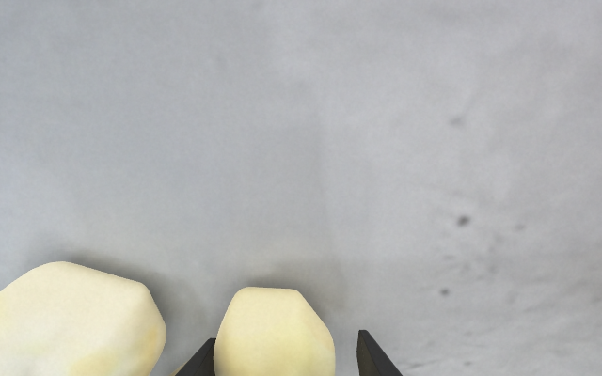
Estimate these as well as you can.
What's the distance to the surface at 69,303 from the camera position, in m? Answer: It's 0.083 m away.
Along the viewing direction, how far away is the surface at 92,290, in m? Answer: About 0.089 m.
How far does the surface at 70,323 lie from the point of view of this shot, in m? Answer: 0.081 m.
